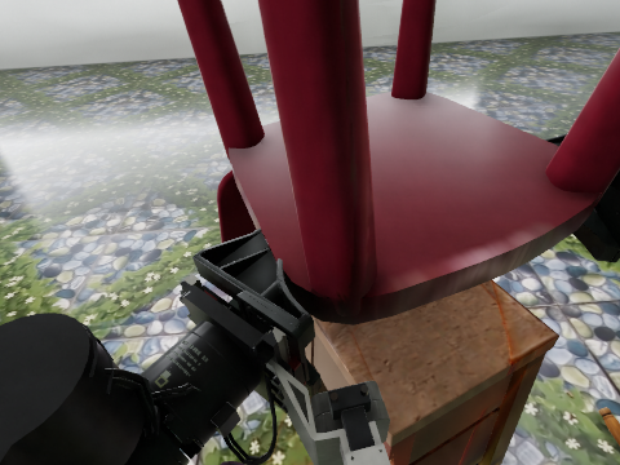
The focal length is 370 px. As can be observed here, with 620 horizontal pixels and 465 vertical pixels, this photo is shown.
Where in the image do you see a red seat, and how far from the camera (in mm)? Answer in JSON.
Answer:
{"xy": [395, 239], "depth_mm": 270}

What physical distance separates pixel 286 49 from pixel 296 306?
5.59 inches

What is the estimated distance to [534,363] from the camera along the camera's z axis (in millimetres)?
408

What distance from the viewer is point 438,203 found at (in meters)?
0.296

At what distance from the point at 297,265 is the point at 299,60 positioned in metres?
0.157

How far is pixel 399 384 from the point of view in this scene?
35.4cm

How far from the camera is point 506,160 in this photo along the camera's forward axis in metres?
0.334

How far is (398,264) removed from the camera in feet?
0.827

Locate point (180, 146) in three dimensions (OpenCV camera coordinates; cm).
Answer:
(-56.0, -37.2, 163.3)

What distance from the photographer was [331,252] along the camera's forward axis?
20.1 cm

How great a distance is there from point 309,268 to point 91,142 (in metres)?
1.839

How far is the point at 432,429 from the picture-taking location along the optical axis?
0.403 metres

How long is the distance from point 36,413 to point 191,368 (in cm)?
8.9

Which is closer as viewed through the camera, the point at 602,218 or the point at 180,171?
the point at 602,218

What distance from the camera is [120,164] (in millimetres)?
1535

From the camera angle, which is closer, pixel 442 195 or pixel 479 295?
pixel 442 195

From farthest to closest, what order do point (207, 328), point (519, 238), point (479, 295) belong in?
point (479, 295)
point (519, 238)
point (207, 328)

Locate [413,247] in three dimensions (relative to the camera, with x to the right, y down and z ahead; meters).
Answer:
(0.075, 0.011, 0.262)
